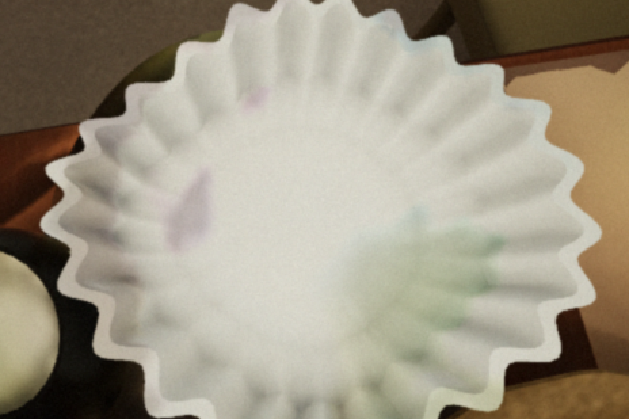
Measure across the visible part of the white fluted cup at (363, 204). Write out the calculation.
Actual size: about 13.9 cm
Edge pixels: (56, 204), (574, 204)
Size in the image = 574 - 56 = 518 px
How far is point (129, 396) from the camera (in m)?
0.17
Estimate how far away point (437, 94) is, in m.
0.17
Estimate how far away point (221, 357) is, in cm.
17.0
